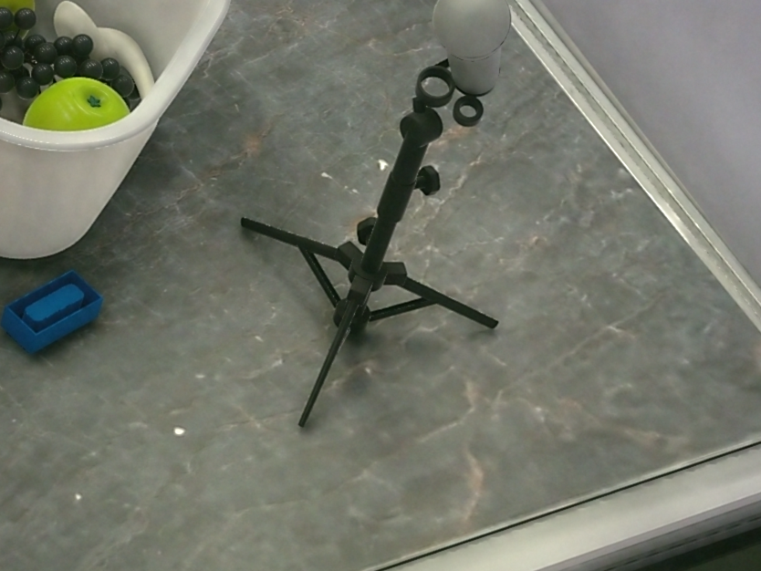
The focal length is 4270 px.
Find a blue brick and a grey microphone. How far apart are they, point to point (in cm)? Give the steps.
Blue brick: pixel (34, 322), depth ~ 287.7 cm
Grey microphone: pixel (467, 35), depth ~ 266.3 cm
Offset in the image plane ~ 34.0 cm
Depth offset = 287.7 - 266.3 = 21.4 cm
Total distance = sqrt(offset in the image plane**2 + depth offset**2) = sqrt(34.0**2 + 21.4**2) = 40.2 cm
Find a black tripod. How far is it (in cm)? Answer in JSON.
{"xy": [402, 181], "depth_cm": 286.3}
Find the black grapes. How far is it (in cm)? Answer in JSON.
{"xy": [15, 55], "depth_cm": 299.3}
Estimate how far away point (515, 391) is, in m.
2.981
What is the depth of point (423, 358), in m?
2.981
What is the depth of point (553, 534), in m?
2.905
